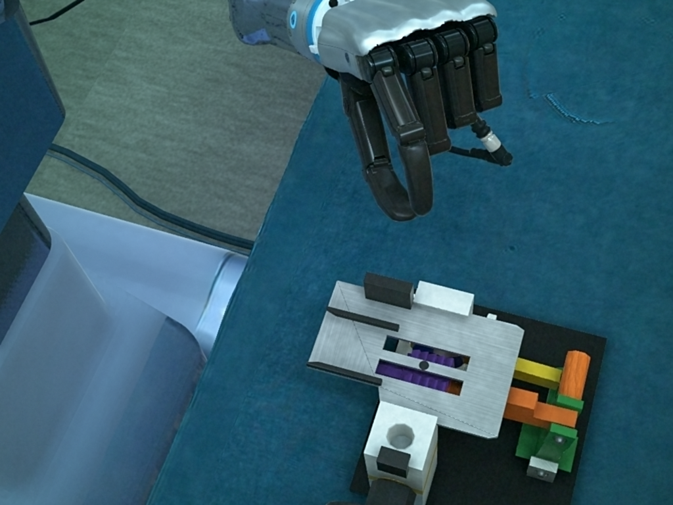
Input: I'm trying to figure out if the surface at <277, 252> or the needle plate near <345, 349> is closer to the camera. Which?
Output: The needle plate near <345, 349>
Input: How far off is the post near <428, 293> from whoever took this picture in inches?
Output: 27.7 inches
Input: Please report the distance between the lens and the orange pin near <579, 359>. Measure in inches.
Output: 27.5 inches
